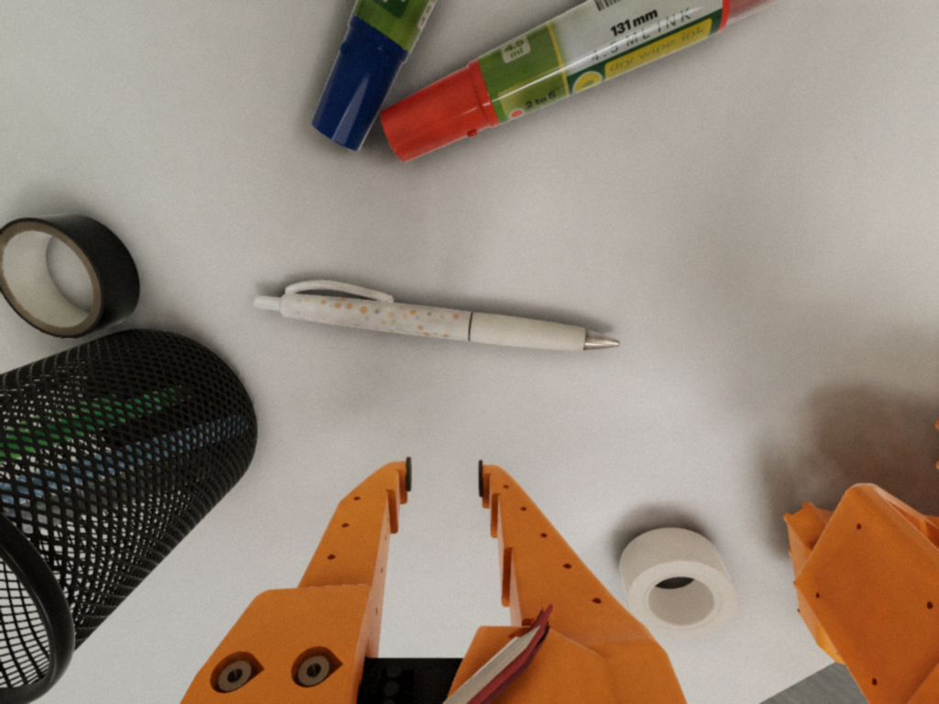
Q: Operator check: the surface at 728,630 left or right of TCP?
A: right
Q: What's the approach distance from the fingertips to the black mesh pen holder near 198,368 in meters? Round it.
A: 0.06
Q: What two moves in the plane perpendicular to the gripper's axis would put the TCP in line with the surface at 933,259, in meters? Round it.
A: 0.16 to the right, 0.05 up
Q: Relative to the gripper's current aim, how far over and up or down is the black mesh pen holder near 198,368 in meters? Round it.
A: 0.10 to the left, 0.01 up
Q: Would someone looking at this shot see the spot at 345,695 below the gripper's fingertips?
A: yes
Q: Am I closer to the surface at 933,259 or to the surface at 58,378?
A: surface at 58,378
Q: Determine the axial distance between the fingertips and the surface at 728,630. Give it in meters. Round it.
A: 0.04
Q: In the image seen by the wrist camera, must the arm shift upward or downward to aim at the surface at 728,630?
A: down
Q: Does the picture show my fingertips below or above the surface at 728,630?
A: above
